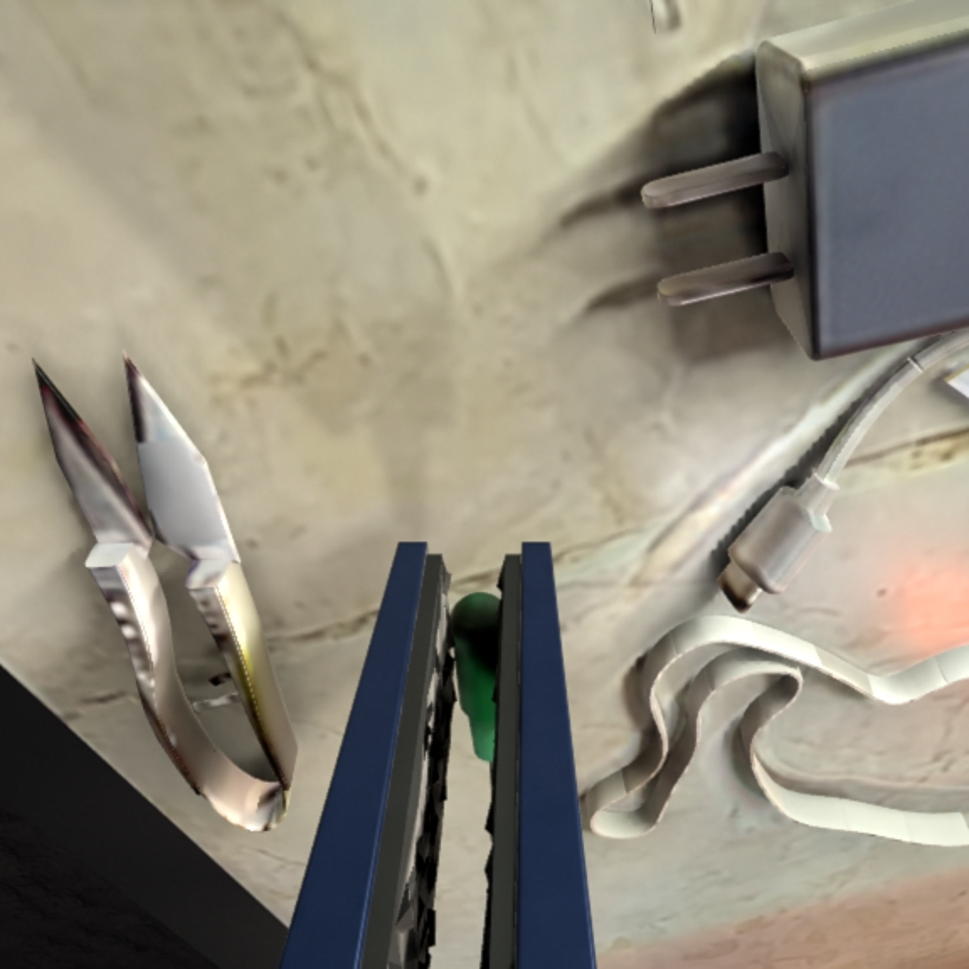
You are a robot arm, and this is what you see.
Which way to the white elastic strip @ (778, 646) from the tool tip, left or right?
Options: right | left
right
On which side, left or right, of the fingers is the metal thread snips @ (177, 527)?
Options: right | left
left
Quick check: fingertips to the white elastic strip @ (778, 646), along the approach axis, how far? In mm, please.
29 mm
